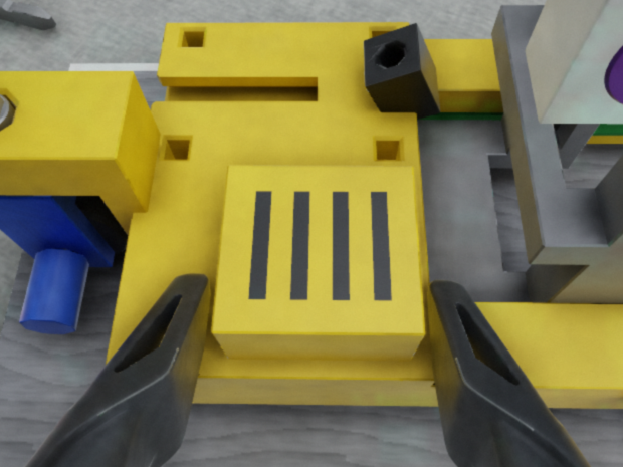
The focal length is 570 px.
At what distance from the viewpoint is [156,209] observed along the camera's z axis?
0.106 m

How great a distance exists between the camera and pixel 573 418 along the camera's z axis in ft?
0.388

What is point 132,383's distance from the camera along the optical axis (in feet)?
0.236

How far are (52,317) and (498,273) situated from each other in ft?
0.290

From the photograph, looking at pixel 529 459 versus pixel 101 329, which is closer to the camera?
pixel 529 459

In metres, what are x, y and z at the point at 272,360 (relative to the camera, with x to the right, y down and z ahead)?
(-0.006, 0.021, 0.093)

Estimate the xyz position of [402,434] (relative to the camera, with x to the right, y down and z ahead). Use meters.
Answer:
(0.019, 0.041, 0.118)

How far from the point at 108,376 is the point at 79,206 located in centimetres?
5.2

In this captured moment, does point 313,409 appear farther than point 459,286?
Yes

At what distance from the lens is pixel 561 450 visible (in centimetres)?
6.4

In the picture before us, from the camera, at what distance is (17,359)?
0.414 ft

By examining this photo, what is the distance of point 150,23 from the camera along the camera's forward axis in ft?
0.609

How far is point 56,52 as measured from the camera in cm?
18.3

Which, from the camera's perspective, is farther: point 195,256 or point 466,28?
point 466,28

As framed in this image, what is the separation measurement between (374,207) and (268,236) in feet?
0.055

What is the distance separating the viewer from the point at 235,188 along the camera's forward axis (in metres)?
0.090

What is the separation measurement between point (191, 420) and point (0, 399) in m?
0.042

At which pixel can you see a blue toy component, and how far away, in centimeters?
(58,303), 11.4 centimeters
